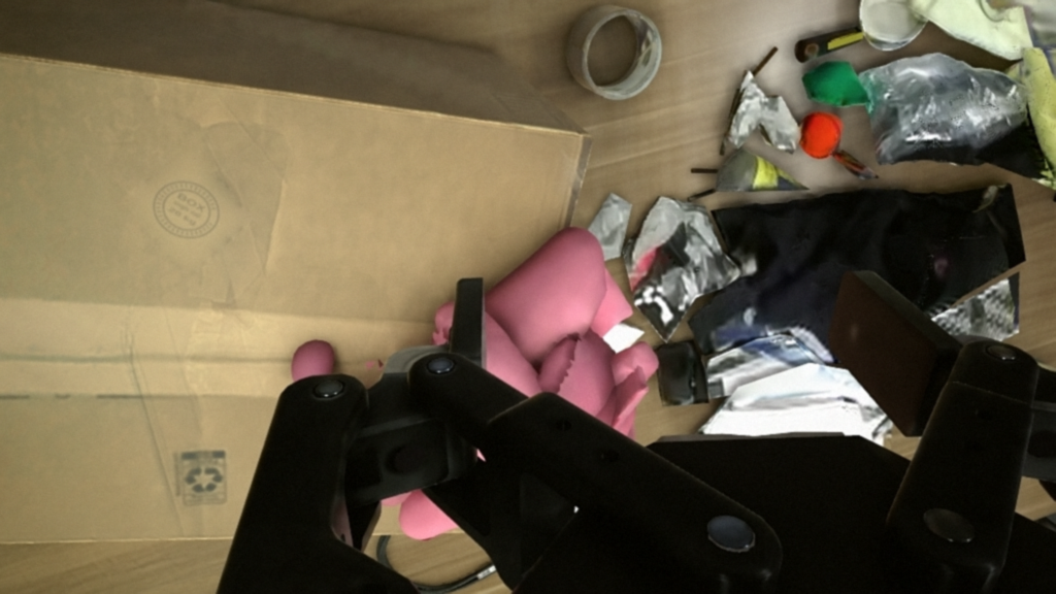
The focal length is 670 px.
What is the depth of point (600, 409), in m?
0.43
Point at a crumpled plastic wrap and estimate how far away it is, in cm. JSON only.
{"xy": [924, 121], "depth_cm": 71.7}
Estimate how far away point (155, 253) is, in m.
0.40
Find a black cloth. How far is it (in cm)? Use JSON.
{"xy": [889, 227], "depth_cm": 81.7}
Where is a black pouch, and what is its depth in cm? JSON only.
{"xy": [681, 375], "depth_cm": 85.2}
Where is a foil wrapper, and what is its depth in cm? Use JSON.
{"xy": [678, 241], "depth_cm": 77.9}
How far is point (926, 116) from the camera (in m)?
0.71
